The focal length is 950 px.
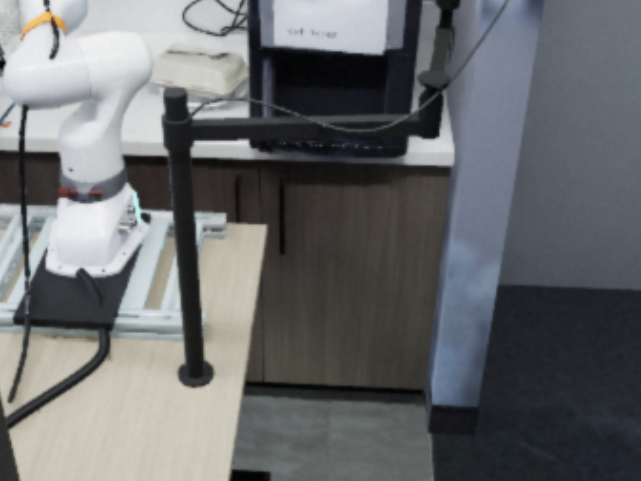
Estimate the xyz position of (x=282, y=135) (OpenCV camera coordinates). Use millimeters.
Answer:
(-52, -143, 1299)

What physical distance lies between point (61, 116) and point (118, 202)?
0.631 metres

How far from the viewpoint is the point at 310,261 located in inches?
93.99

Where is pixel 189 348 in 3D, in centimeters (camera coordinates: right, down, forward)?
(-20.9, 17.2, 151.4)

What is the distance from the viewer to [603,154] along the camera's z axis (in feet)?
9.370

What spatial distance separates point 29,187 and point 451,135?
1018 mm

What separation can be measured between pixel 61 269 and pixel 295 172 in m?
0.704

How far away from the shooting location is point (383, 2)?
1911 millimetres

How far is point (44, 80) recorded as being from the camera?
154.1 cm

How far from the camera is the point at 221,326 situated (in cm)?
166.7

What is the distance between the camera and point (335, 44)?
197.0 cm

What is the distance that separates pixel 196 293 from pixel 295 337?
1110 millimetres

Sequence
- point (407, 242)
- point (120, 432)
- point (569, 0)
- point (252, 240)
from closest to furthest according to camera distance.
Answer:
1. point (120, 432)
2. point (252, 240)
3. point (407, 242)
4. point (569, 0)

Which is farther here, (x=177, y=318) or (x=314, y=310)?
(x=314, y=310)

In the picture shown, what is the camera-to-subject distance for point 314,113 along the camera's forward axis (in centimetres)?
215.9

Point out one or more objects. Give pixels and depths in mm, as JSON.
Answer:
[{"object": "cabinet door", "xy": [356, 259], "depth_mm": 2378}]

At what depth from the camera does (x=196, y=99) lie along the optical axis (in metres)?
2.330

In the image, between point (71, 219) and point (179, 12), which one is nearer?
point (71, 219)
